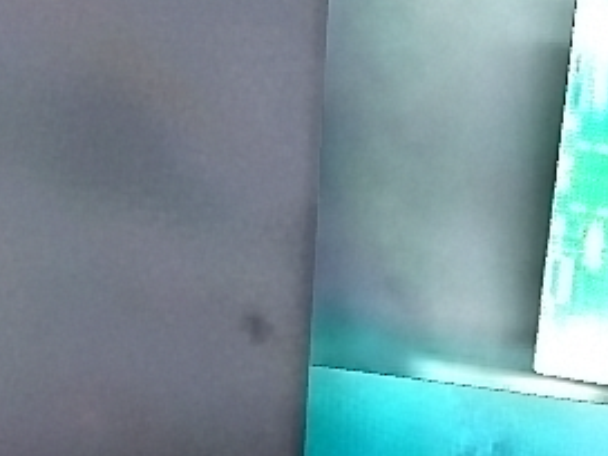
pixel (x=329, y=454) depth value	23.7 cm
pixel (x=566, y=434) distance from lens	23.6 cm
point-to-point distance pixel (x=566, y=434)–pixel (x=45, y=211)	21.0 cm
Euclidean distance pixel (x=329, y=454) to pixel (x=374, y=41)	17.3 cm
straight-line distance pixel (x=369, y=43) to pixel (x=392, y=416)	15.7 cm
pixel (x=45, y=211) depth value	15.4 cm
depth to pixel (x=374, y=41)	24.4 cm
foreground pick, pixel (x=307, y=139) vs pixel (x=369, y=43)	pixel (x=307, y=139)
